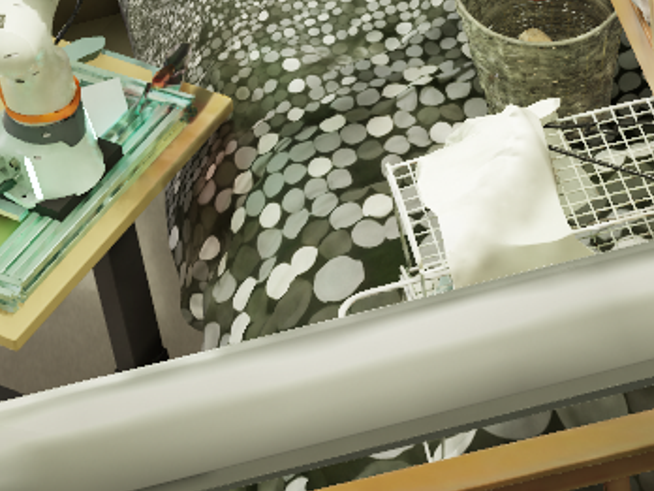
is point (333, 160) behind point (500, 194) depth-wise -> yes
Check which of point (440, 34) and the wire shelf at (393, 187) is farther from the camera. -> point (440, 34)
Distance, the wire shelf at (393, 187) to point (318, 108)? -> 69cm
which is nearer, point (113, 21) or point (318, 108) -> point (318, 108)
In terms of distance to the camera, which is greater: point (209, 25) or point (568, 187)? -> point (209, 25)
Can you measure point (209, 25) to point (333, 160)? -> 49cm
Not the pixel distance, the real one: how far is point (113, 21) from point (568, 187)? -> 209cm
